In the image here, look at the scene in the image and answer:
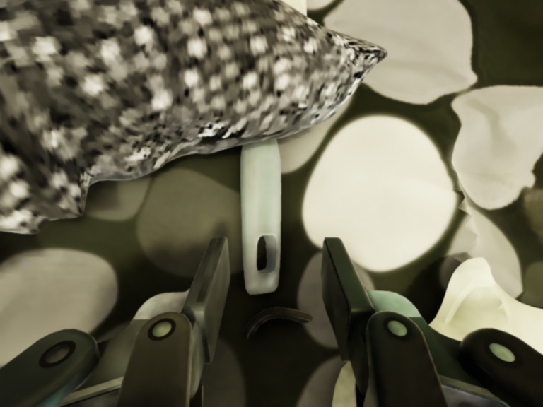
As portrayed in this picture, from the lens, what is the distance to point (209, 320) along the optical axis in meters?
0.07

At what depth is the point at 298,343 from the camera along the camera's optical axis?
4.92 inches

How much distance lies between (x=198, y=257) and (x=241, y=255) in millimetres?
25

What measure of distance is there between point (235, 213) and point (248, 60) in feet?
0.28

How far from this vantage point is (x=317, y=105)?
10.4 cm

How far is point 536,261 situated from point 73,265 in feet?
0.93

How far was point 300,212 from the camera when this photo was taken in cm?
15.1

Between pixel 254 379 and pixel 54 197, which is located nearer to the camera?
pixel 54 197

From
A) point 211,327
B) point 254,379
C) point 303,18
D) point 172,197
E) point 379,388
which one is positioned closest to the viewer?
point 379,388

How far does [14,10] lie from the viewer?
0.213ft

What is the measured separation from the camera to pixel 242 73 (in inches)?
3.51

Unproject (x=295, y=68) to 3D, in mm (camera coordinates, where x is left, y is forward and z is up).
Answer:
(-9, 94, 51)

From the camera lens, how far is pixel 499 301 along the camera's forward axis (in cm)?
10.6

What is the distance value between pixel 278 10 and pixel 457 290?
139 mm

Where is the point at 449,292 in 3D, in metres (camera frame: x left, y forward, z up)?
(-0.081, 0.113, -0.040)

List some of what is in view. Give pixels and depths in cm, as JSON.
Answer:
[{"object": "utensil handle", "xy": [259, 218], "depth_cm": 13.5}, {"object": "thin dark curved strip", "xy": [285, 314], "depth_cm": 12.9}]

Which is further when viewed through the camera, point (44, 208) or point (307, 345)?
point (307, 345)

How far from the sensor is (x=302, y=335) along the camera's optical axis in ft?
0.41
